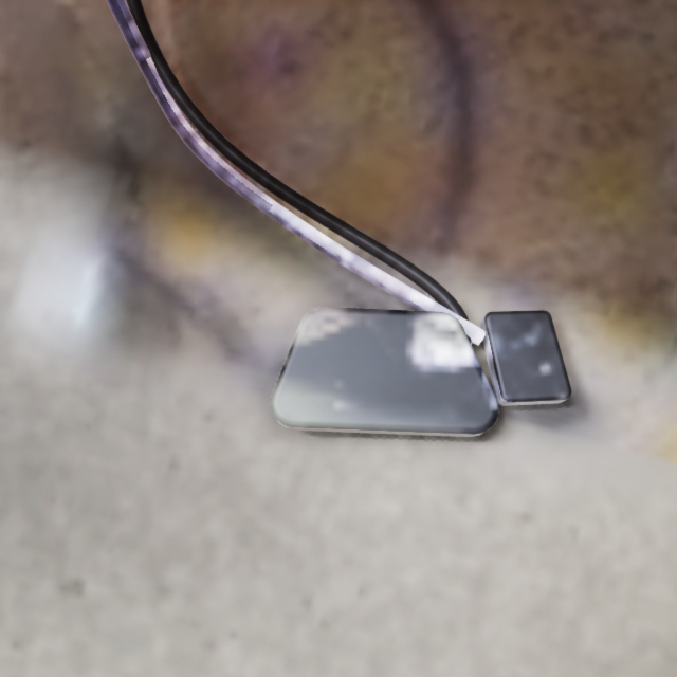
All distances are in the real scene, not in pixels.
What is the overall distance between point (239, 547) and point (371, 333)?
0.413 feet

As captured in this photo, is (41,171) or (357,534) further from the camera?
(41,171)

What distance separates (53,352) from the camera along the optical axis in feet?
1.698

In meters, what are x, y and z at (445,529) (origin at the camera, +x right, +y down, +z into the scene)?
(0.054, 0.096, 0.502)

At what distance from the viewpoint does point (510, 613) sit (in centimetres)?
49.5

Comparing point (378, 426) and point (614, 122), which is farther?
point (614, 122)

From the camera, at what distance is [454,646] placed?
0.493 metres

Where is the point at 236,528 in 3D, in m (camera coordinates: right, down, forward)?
(-0.051, 0.095, 0.503)

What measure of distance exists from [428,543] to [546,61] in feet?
0.868

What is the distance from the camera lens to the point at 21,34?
54.7 centimetres

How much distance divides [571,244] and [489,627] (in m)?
0.200

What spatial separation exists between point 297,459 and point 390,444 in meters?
0.048

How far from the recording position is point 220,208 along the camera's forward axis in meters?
0.530

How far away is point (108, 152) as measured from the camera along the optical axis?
535 mm

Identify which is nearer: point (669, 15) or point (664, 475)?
point (664, 475)

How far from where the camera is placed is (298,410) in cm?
48.7

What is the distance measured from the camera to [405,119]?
1.765 ft

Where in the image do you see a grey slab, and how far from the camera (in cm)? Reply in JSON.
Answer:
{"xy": [318, 376], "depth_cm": 49.0}
